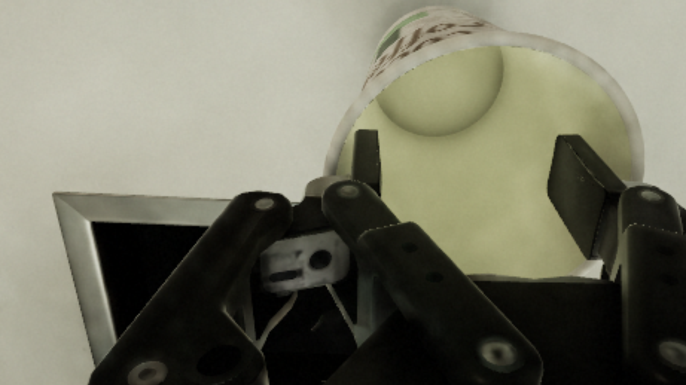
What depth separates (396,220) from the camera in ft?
0.366

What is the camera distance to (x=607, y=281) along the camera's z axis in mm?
100

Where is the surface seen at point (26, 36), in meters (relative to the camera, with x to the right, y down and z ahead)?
(-0.155, -0.077, 0.270)

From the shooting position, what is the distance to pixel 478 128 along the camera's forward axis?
244 millimetres

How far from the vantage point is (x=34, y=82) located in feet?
0.922

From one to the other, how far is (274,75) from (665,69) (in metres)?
0.197

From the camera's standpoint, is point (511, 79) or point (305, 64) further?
point (305, 64)

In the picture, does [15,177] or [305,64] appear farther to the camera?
[15,177]

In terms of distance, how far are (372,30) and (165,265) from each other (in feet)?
1.286

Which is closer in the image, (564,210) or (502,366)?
(502,366)

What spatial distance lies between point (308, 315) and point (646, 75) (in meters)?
0.355

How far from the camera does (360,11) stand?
25.4cm

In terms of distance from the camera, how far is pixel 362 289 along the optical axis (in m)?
0.107

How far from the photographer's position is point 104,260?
34.0 cm

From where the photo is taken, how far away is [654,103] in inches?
10.54

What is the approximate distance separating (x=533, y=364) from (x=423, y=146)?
0.179m

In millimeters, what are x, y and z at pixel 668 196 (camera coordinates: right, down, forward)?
(75, 1, 119)

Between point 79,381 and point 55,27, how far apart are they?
9.63 inches

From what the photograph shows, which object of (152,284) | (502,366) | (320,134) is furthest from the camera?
(152,284)

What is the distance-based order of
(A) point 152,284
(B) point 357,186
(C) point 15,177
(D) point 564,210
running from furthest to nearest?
1. (A) point 152,284
2. (C) point 15,177
3. (D) point 564,210
4. (B) point 357,186

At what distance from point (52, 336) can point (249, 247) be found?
1.061 feet

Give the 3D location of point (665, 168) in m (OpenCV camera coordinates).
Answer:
(0.178, -0.013, 0.285)

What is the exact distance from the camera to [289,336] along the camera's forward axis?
48.5 cm
